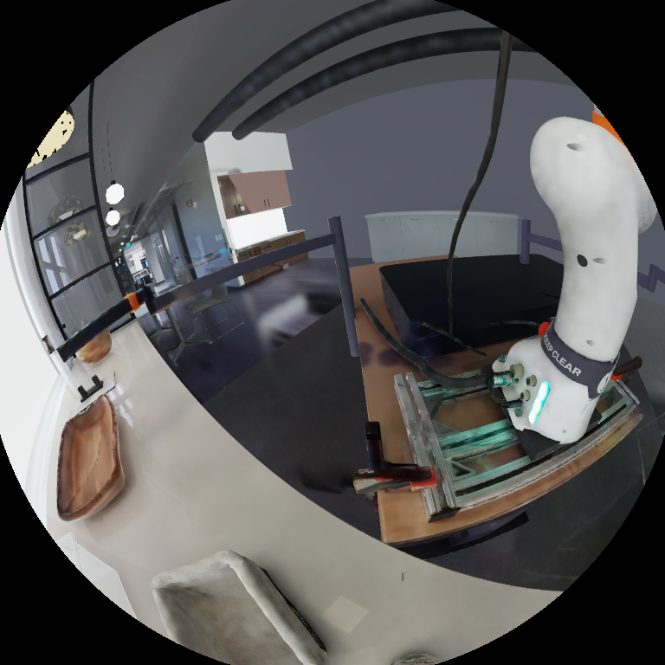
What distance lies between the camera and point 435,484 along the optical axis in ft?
0.793

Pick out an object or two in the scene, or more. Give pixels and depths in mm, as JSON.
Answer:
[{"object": "brown tray", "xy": [100, 470], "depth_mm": 312}]

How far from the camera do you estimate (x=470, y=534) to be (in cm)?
42.9

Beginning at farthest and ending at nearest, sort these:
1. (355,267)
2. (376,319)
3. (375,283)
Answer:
(355,267), (375,283), (376,319)

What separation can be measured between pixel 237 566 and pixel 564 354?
438mm

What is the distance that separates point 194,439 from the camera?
0.425 metres

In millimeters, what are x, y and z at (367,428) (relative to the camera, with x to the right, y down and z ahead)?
(57, 155, 364)

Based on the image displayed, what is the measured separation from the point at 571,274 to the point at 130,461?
2.781 ft

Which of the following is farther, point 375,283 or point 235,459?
point 375,283

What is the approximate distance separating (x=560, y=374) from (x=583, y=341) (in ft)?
0.186

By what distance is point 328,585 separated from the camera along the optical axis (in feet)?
0.578

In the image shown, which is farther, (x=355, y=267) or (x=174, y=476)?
(x=355, y=267)

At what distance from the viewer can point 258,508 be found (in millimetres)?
288

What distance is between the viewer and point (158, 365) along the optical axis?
743mm

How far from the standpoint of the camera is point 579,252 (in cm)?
13.4

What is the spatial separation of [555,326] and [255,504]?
503 millimetres

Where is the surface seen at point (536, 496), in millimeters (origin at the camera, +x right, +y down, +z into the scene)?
(295, 237, 196)

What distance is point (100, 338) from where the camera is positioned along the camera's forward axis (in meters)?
0.873
